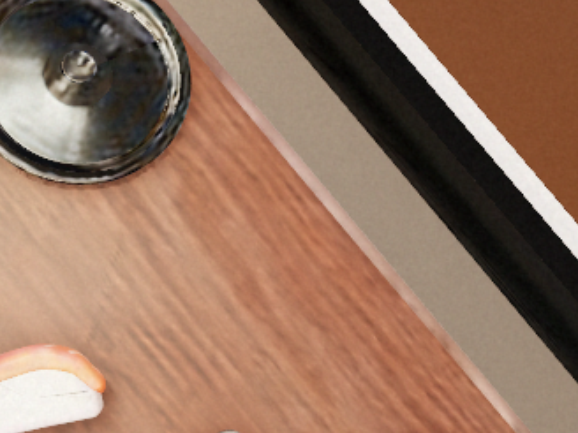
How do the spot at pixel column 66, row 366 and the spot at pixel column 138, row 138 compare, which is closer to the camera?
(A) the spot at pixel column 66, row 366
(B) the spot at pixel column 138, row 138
(A) the spot at pixel column 66, row 366
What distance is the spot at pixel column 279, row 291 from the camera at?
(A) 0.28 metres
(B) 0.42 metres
(A) 0.28 metres
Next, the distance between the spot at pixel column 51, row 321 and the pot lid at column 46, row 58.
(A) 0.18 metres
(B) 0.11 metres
(B) 0.11 metres
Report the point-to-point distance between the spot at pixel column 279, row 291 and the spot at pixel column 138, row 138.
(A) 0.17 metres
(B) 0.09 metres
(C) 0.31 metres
(B) 0.09 metres
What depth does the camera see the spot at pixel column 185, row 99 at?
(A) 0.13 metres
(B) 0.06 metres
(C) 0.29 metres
(C) 0.29 metres
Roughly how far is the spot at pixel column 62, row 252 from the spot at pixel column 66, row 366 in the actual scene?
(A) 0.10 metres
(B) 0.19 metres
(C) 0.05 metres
(C) 0.05 metres
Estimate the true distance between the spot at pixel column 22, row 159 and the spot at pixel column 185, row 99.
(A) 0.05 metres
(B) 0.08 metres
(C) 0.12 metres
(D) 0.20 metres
(B) 0.08 metres
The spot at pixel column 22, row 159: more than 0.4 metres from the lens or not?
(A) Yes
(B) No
(B) No
